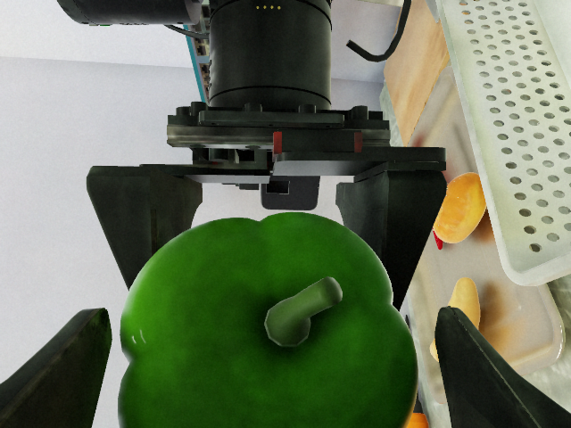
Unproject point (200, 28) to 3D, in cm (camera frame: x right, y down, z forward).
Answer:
(-9.1, -19.7, 39.6)

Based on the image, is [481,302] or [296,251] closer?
[296,251]

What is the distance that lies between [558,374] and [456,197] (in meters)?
0.17

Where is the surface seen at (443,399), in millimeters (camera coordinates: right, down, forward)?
(180, 211, 422)

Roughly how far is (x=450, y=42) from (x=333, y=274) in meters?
0.27

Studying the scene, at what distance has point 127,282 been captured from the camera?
12.3 cm

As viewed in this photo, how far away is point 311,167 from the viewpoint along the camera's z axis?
144 mm

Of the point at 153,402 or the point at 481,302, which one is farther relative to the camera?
the point at 481,302

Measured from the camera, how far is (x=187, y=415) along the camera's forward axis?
0.249 ft

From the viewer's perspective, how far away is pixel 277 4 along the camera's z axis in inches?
5.82

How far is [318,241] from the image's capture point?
0.345ft

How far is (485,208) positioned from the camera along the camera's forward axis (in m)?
0.36

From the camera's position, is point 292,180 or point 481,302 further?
point 481,302

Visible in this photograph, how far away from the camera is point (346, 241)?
0.11 meters

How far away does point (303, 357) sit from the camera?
91 mm

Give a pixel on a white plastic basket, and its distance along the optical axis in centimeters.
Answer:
(558,265), 17.8 centimeters

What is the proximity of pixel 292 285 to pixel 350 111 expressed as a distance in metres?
0.07

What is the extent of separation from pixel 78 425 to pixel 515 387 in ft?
0.31
